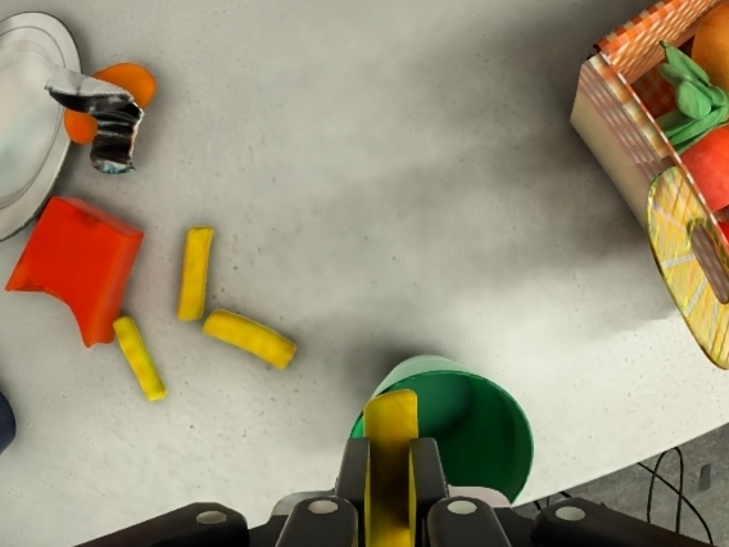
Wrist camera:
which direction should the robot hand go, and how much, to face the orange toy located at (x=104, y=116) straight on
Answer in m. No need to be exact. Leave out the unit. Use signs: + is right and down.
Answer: -0.14, -0.14
